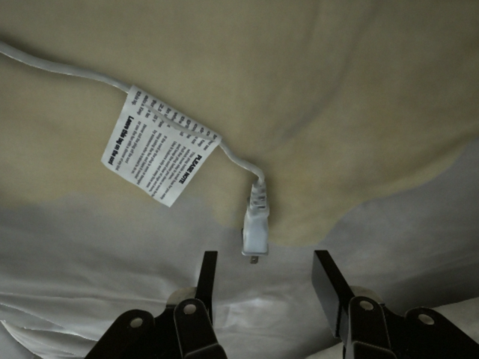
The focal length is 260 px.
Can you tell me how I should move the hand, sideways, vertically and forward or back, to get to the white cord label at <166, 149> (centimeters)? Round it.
Left by 5 cm; up by 6 cm; forward by 1 cm.
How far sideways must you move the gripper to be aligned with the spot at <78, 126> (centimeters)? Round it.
Left by 10 cm.
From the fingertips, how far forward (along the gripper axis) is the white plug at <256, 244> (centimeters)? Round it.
3 cm.
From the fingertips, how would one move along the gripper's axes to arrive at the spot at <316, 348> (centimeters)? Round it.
Right by 8 cm; down by 22 cm; forward by 13 cm.
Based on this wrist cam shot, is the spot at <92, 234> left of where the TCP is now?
Yes.
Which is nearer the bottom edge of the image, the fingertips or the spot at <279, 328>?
The spot at <279, 328>.
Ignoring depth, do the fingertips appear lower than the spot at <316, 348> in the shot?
No.
